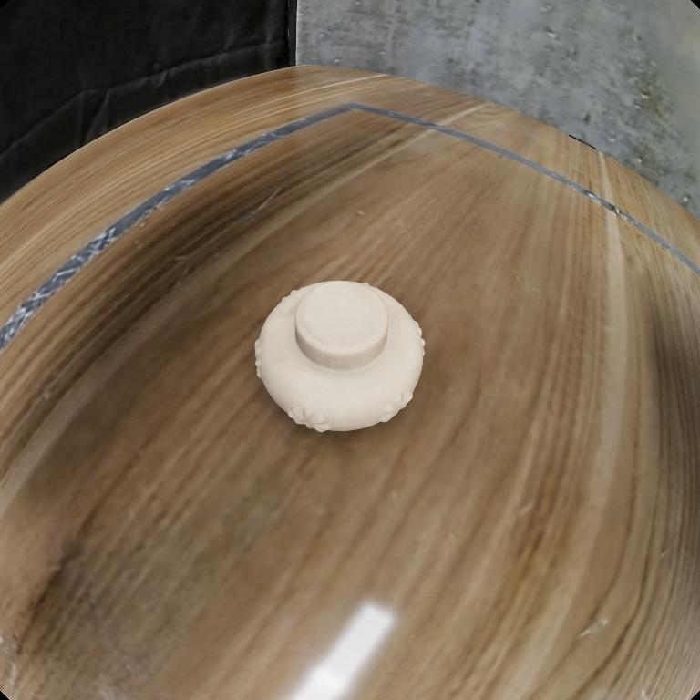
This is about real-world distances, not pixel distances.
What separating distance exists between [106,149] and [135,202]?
0.167 metres

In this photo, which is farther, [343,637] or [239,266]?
[239,266]

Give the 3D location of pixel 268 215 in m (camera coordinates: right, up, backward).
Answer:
(-0.041, 0.068, -0.158)

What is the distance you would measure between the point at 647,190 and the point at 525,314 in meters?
0.375

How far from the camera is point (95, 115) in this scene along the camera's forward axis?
247 mm

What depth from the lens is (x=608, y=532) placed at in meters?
0.079

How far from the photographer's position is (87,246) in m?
0.146

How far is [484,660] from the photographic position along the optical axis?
0.060 m

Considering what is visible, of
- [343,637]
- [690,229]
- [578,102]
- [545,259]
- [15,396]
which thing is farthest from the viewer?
[578,102]

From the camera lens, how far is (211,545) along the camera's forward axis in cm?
7.7

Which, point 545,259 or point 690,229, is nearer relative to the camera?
point 545,259

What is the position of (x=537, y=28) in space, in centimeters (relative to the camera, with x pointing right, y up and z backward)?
(24.9, 42.7, -24.9)

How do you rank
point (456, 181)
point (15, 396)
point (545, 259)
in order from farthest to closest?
point (456, 181) → point (545, 259) → point (15, 396)

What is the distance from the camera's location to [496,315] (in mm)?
128

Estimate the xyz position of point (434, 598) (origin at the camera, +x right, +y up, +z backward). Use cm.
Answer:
(2.3, -6.8, -7.2)

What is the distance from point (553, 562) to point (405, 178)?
207mm

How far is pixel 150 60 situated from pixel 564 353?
516 millimetres

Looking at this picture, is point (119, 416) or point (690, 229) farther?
point (690, 229)

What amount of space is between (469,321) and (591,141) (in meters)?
0.456

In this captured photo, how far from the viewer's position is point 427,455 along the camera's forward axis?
9.6cm

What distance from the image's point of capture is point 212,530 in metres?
0.080

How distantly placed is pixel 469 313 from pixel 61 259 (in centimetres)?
21.9

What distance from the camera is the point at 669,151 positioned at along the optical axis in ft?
0.827
